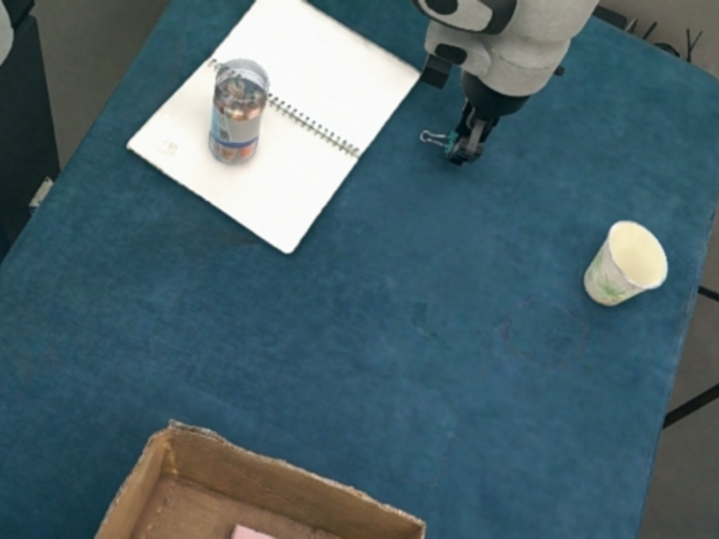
Q: distance between the clear plastic jar at column 242, row 144 and the white paper cup at column 642, row 270? (in centimeters) Answer: 46.2 cm
Has the clear plastic jar at column 242, row 144 got more than 200 cm of space between it and the camera? True or false? Answer: False
is the white paper cup at column 642, row 270 further away than 60 cm from cam
True or false? Answer: True
